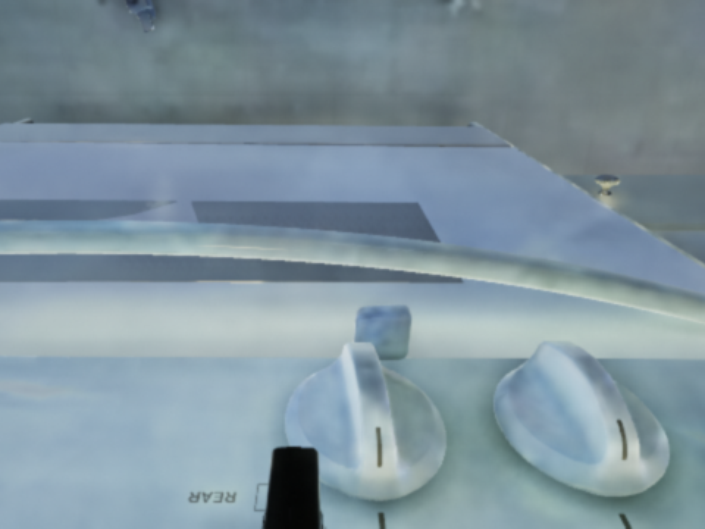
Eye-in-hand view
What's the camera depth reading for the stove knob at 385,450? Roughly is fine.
17 cm.
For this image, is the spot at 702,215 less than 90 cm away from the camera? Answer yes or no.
Yes.
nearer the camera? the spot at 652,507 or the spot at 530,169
The spot at 652,507.
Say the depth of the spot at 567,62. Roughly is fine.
97 cm.
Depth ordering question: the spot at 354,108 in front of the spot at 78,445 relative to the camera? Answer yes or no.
No.
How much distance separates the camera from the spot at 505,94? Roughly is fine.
99 cm.
